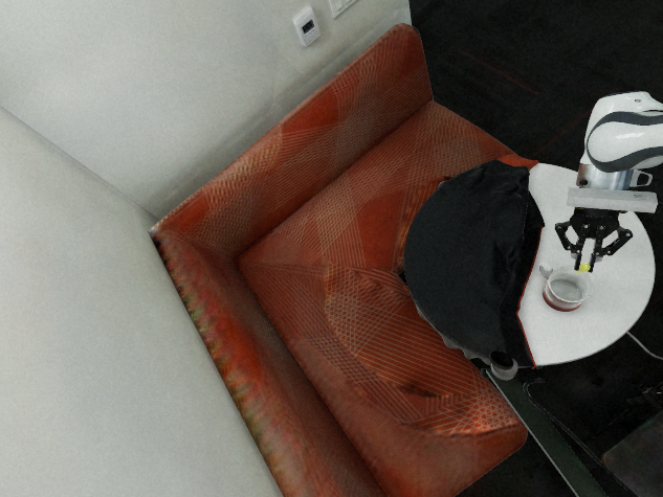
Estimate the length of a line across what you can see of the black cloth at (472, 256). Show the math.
Physical size ≈ 58.8 cm
Opposite edges: (467, 358), (478, 164)
Apparent size = √((478 - 467)² + (358 - 164)²) = 194 px
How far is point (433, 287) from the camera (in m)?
1.189
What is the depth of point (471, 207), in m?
1.205
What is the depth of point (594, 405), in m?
1.507
